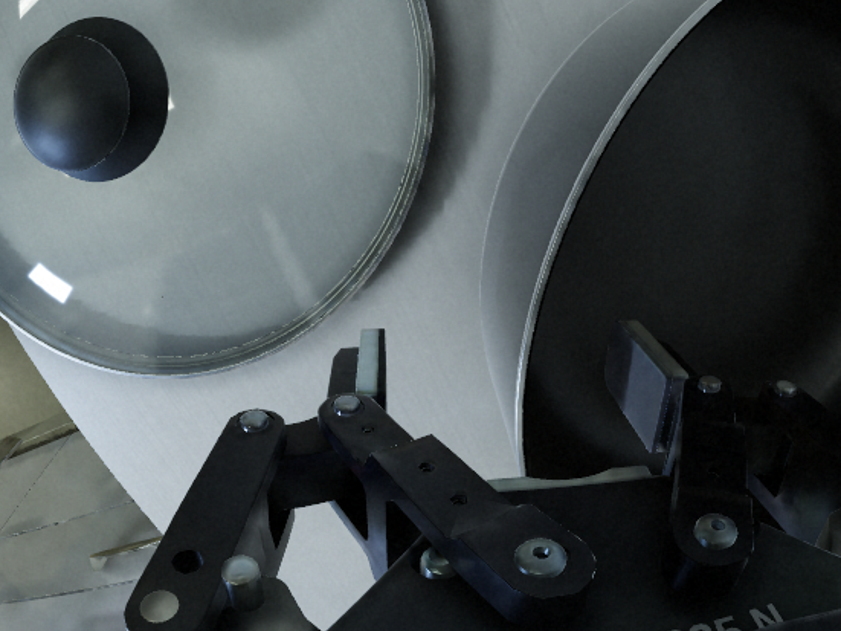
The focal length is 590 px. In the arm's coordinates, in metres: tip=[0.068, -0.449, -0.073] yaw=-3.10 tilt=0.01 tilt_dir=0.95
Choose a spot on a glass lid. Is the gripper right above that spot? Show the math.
Glass lid: at (147, 208)
Where the gripper would land: (493, 339)
Error right in the image ≈ -0.120 m
Error up in the image ≈ 0.033 m
Image right, in the arm's axes = (cos(yaw), sin(yaw)) = (cos(-3.10), sin(-3.10)) = (-0.999, -0.042)
Image up, in the arm's axes = (-sin(yaw), cos(yaw)) = (0.042, -0.999)
Move = error right × image right + error up × image up = -0.120 × (-0.999, -0.042) + 0.033 × (0.042, -0.999) = (0.121, -0.028) m
Goal = tip + move = (0.068, -0.449) + (0.121, -0.028) = (0.189, -0.477) m
Length of the move = √(0.121² + (-0.028)²) = 0.124 m
Lined up (within 0.02 m)? 0.124 ≥ 0.02, so no
